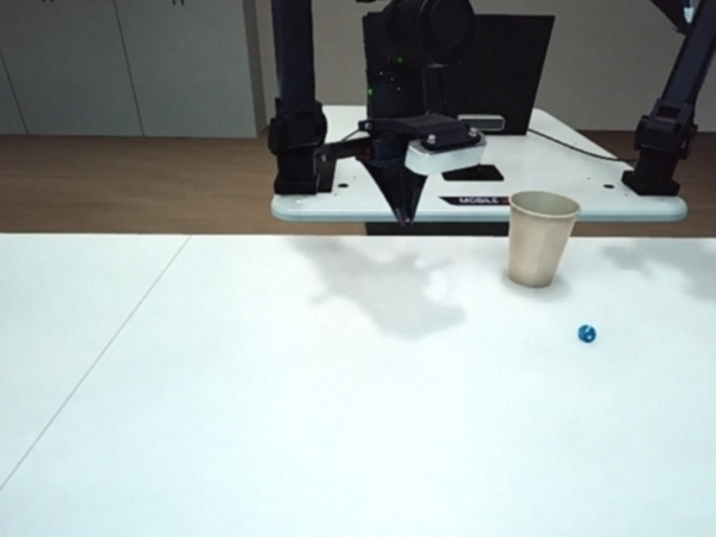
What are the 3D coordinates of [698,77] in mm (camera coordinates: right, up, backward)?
(517, 290, -689)

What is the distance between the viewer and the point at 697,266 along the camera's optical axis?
0.574m

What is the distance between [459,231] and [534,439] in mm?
601

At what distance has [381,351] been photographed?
445 millimetres

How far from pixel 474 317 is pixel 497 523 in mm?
220

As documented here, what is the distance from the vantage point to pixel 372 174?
0.517 m

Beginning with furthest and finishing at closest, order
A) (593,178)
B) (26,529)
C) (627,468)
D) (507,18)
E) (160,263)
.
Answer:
(507,18) → (593,178) → (160,263) → (627,468) → (26,529)

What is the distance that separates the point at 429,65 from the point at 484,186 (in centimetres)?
44.6

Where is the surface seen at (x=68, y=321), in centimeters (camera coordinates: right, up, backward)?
(-28.2, -5.1, -49.3)

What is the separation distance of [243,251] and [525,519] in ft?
1.443

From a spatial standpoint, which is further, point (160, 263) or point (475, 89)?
point (475, 89)

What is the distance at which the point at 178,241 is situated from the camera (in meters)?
0.644

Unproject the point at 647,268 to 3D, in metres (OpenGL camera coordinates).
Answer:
(0.357, 0.000, -0.571)

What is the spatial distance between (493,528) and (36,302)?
1.605ft

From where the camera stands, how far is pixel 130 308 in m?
0.511

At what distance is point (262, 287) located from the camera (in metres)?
0.543

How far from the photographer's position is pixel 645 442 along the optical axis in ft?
1.144

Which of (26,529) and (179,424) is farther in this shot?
(179,424)

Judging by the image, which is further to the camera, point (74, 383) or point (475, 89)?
point (475, 89)

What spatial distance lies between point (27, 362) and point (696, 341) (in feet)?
2.015

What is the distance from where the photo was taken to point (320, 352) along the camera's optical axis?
0.445 metres

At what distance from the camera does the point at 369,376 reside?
0.417m

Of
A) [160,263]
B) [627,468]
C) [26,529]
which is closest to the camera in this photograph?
[26,529]
